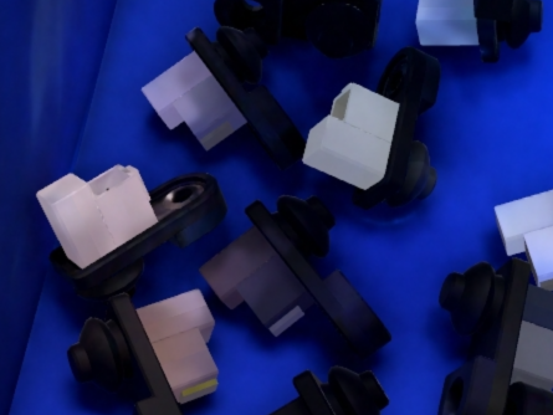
Along the camera's viewing axis, the black bracket located at x=206, y=75 is 288 millimetres out.
The point at x=466, y=100 sits 301 millimetres from the camera.
The camera is separated from the point at x=98, y=384 by 253 millimetres.
